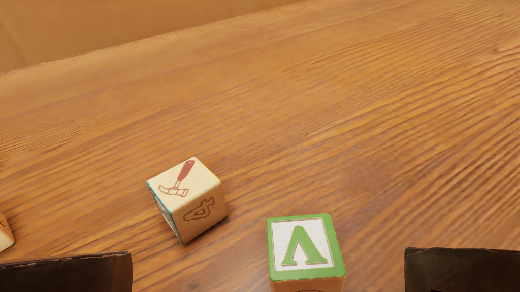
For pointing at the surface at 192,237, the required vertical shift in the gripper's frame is down.
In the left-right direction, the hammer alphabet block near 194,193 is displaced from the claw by 3 cm left.
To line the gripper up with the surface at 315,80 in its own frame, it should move 6 cm right and 9 cm up.
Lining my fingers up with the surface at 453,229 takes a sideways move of 10 cm right.
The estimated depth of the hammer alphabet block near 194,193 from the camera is 14 cm.
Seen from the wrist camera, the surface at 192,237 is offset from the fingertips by 4 cm left.
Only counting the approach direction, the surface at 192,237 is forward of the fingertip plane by 7 cm.
